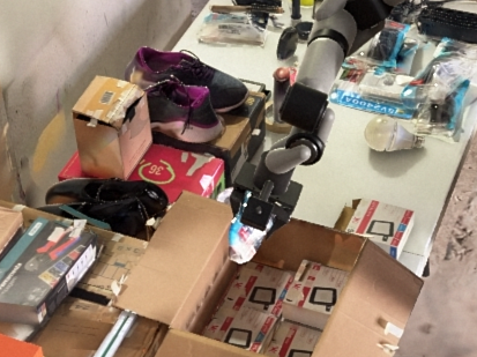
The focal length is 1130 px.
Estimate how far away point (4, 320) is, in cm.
181.6
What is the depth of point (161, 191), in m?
2.02
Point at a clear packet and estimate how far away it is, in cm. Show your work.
Position in the image: (210, 29)
Edges: (199, 29), (266, 31)
Size in the image = √((266 − 199)² + (31 − 29)²) = 67 px
Real size ≈ 16.0 cm
Depth = focal length × real size / size in the image = 1130 × 16.0 / 67 = 269.9 cm
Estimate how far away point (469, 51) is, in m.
2.53
